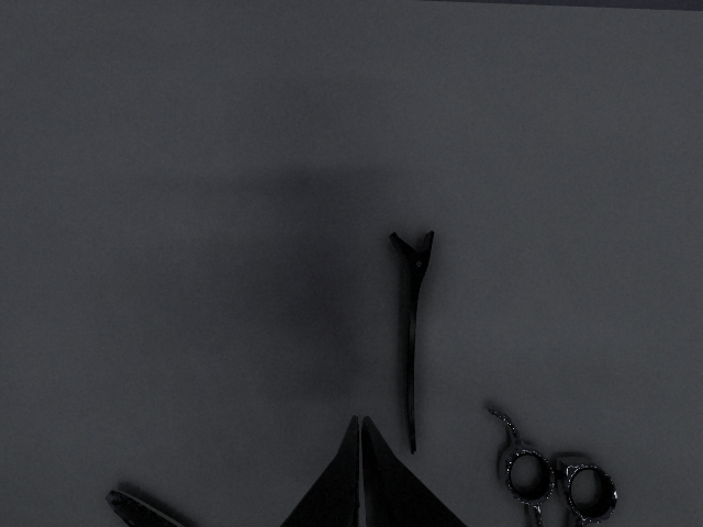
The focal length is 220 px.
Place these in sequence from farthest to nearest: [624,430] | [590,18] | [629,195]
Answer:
[590,18], [629,195], [624,430]

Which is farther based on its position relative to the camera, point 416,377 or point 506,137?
point 506,137

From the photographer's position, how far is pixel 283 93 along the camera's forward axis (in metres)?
0.144

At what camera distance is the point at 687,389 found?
0.405ft

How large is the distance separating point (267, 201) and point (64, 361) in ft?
0.448

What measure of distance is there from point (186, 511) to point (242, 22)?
0.293m

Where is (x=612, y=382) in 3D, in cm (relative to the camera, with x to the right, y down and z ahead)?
(14.7, 6.7, 12.3)

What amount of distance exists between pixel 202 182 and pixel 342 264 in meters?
0.099

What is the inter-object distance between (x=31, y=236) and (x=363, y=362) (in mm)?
203

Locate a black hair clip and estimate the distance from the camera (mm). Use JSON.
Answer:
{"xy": [417, 260], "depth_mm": 117}

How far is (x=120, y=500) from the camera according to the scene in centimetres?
10.3

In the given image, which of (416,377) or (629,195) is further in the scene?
(629,195)

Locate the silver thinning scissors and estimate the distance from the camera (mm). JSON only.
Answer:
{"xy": [531, 499], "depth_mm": 108}

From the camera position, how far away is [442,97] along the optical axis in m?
0.147

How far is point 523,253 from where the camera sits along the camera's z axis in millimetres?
132

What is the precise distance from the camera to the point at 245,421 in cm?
11.4

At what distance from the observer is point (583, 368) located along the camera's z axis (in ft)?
0.405

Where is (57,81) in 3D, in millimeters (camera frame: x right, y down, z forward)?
(-189, -117, 140)

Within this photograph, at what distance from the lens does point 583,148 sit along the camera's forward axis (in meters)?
0.145
